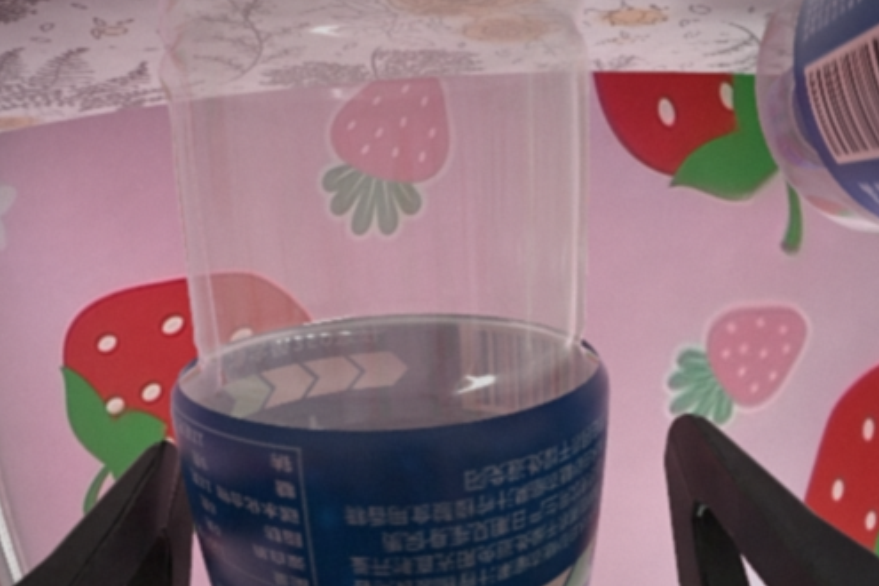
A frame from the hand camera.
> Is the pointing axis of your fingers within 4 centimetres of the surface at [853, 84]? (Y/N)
N.
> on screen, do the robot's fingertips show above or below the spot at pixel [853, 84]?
Below.
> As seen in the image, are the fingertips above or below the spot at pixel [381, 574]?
Above.
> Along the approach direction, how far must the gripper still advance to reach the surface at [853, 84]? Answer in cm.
Roughly 0.9 centimetres.
